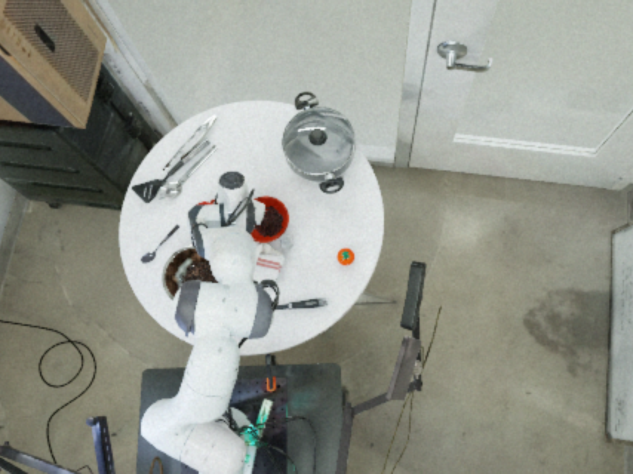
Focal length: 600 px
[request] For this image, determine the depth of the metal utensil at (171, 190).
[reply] 2.10 metres, roughly.
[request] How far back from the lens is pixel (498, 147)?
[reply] About 2.47 metres from the camera.
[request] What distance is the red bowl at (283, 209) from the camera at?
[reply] 2.00 metres from the camera.
